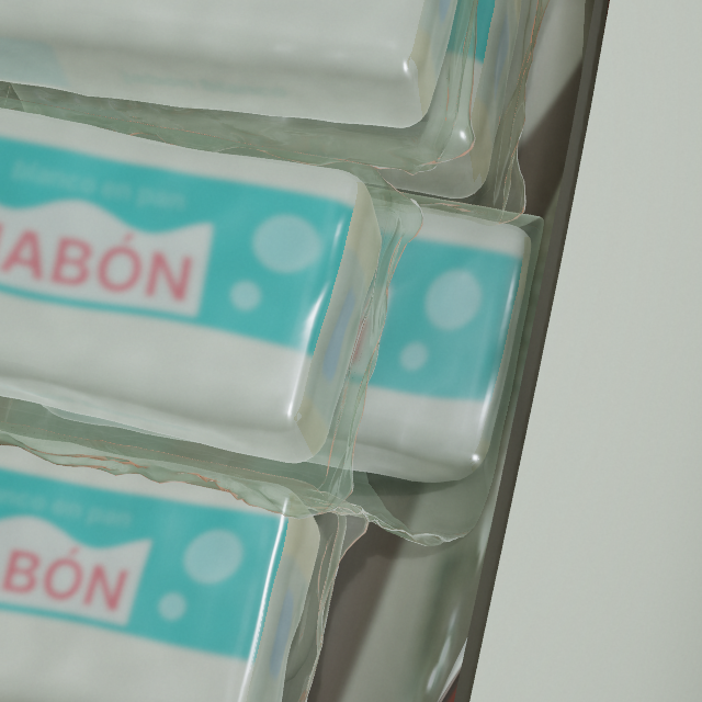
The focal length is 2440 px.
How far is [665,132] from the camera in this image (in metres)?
0.210

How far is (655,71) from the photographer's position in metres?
0.210

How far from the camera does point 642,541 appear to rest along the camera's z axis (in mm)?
208

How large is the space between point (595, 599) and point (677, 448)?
0.015 meters

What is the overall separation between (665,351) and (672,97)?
22mm

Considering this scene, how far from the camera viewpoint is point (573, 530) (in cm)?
20.6

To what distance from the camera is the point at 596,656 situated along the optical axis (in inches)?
8.10

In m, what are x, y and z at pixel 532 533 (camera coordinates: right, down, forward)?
(0.015, 0.015, 0.204)

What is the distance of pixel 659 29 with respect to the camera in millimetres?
211

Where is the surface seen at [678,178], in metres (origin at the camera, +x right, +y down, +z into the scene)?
(0.028, -0.015, 0.211)

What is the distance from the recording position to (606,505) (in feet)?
0.678

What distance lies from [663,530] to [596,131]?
35 mm

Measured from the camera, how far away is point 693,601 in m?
0.211
